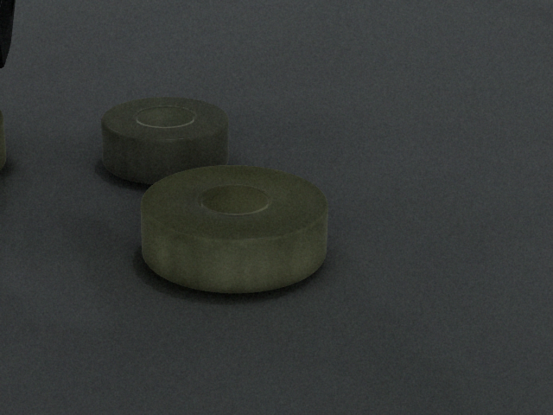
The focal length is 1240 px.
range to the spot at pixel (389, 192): 0.446 m.
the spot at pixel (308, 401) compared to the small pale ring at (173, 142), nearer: The spot at pixel (308, 401).
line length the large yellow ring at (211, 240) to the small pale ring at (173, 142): 0.083 m.
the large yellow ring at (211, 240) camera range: 0.364 m.
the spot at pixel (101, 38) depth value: 0.612 m.
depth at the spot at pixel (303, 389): 0.326 m.
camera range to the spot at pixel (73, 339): 0.347 m.
